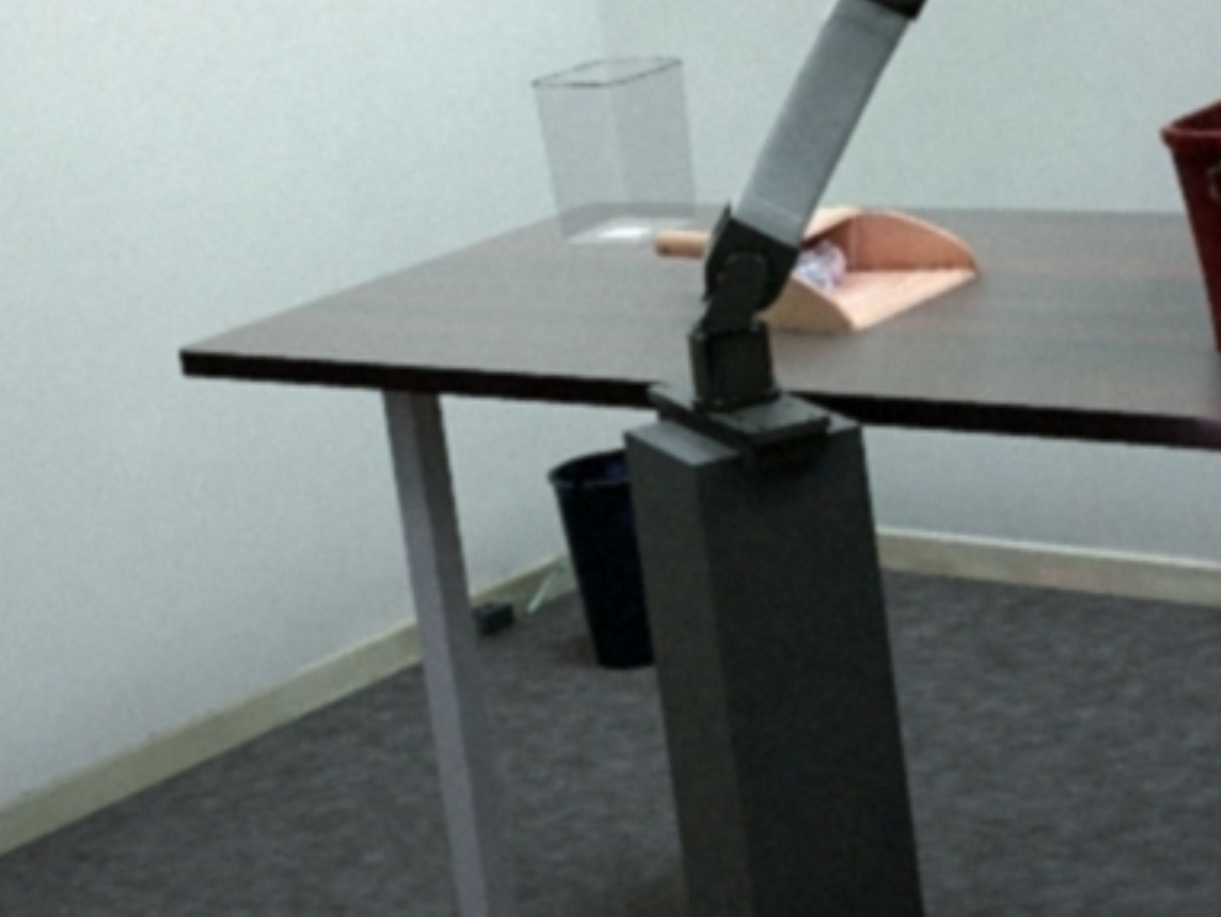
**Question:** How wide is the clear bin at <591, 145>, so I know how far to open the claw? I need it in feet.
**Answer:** 0.5

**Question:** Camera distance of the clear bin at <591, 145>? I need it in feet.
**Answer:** 11.4

